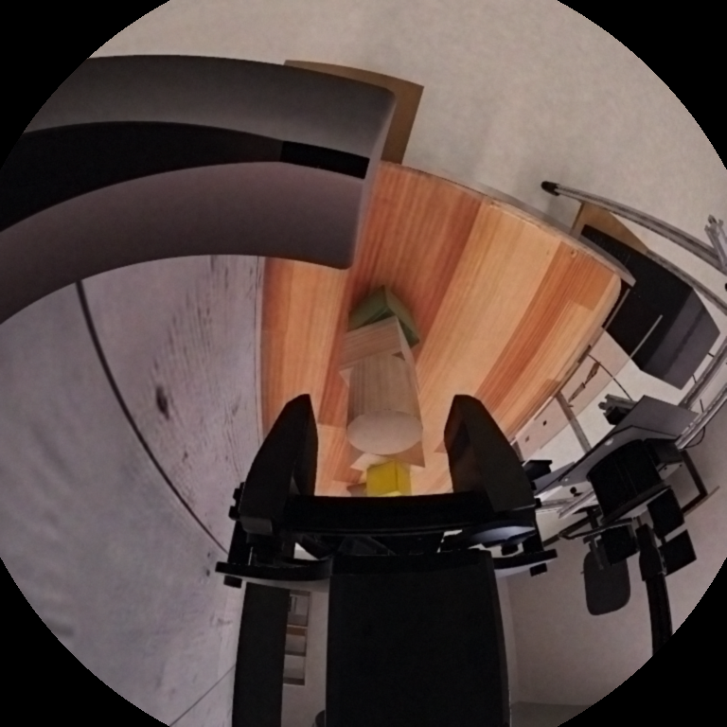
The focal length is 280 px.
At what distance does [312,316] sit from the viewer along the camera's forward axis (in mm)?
173

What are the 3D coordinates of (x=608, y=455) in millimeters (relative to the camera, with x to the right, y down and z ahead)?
(279, 105, 226)

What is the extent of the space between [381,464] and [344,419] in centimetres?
4.9

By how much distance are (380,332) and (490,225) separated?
3.45 inches

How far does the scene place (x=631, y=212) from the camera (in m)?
0.270

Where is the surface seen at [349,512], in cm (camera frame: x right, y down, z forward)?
(-0.4, 4.3, 7.4)

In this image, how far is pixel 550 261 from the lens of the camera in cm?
14.3

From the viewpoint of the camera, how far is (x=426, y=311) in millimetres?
170

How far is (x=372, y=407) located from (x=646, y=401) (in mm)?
281

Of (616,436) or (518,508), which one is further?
(616,436)

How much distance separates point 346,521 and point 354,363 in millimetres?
69

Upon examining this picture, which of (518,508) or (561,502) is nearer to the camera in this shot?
(518,508)

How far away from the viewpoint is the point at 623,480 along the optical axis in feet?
0.643

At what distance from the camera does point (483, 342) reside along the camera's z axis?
0.602 feet

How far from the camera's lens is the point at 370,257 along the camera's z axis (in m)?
0.148

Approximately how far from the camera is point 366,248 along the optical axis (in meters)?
0.145

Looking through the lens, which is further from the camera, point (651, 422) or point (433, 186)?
point (651, 422)

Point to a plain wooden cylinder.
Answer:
[377, 416]

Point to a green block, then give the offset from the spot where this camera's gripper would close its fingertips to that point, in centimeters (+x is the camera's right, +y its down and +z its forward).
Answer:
(381, 304), offset (0.2, -5.0, 3.2)
